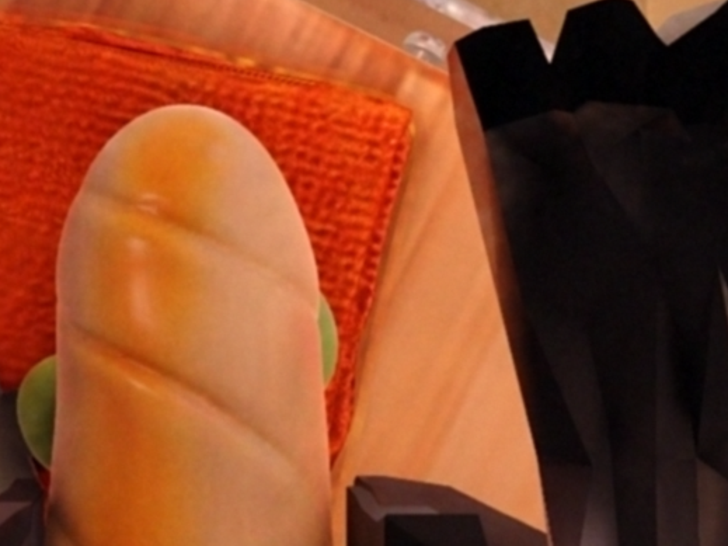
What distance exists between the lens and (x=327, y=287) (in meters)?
0.149

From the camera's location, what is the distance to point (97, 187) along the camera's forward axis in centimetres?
10.3

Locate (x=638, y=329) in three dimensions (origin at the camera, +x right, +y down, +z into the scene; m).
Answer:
(0.007, 0.001, 0.026)

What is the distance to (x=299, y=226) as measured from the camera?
0.365ft

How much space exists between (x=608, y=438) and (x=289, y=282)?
7.9 centimetres

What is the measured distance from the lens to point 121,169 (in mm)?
102

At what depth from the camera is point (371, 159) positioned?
0.487 ft

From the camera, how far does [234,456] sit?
98 millimetres

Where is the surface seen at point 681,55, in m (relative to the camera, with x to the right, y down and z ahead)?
(0.006, -0.004, 0.020)

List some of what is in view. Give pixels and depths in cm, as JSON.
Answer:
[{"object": "toy bread roll", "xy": [194, 291], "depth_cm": 9.9}]

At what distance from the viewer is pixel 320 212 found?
148 mm

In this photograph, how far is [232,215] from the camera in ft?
0.335
